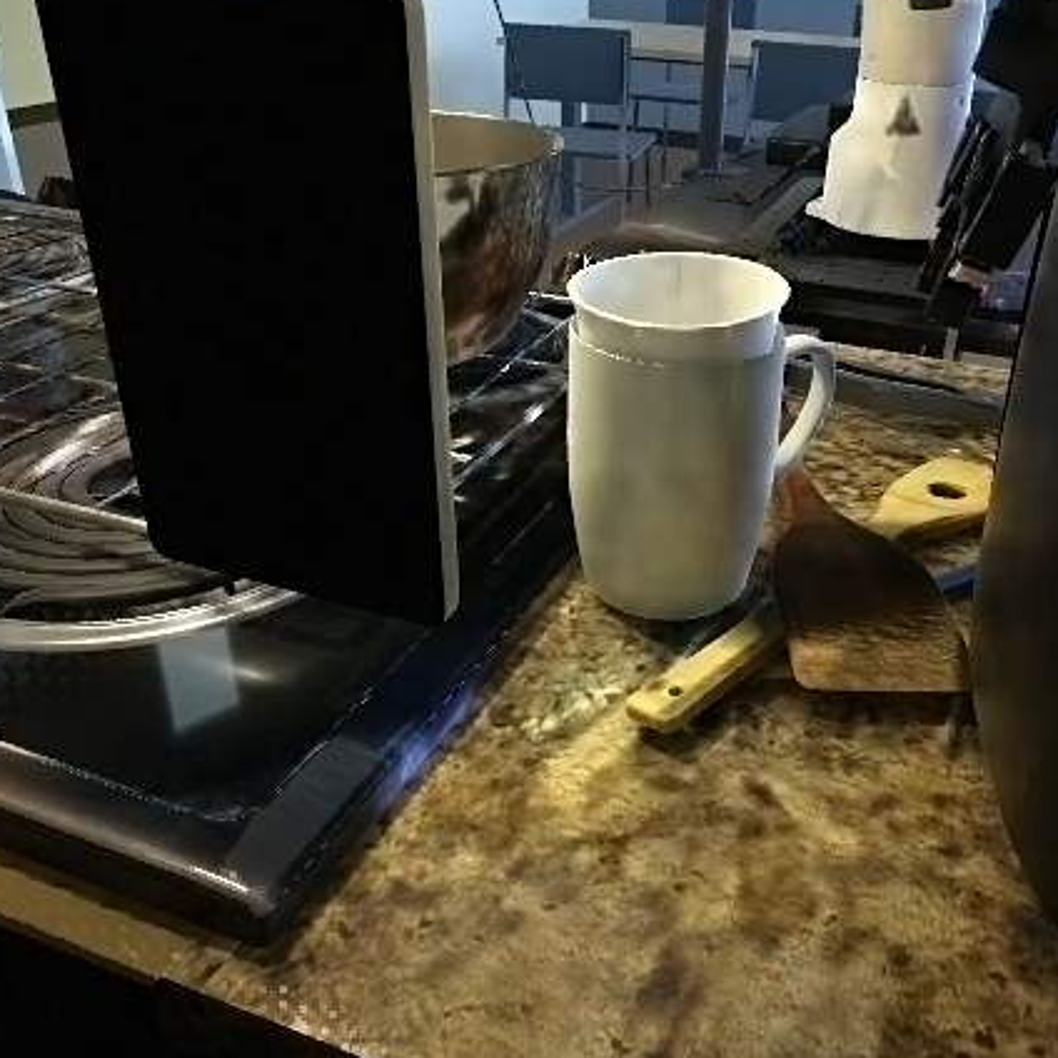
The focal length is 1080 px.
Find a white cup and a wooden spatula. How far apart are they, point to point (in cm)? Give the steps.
White cup: at (704, 295), depth ~ 48.0 cm
Wooden spatula: at (909, 637), depth ~ 44.1 cm
Offset across the image ~ 16.7 cm
Depth offset = 48.0 - 44.1 = 3.9 cm
Straight-line distance = sqrt(offset across the image**2 + depth offset**2) = sqrt(16.7**2 + 3.9**2) = 17.1 cm
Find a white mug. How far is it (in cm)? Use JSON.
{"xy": [707, 447], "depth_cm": 42.5}
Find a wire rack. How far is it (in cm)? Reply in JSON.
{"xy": [53, 505], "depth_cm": 45.4}
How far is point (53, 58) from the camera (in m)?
0.182
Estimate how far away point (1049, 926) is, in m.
0.338
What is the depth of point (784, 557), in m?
0.489
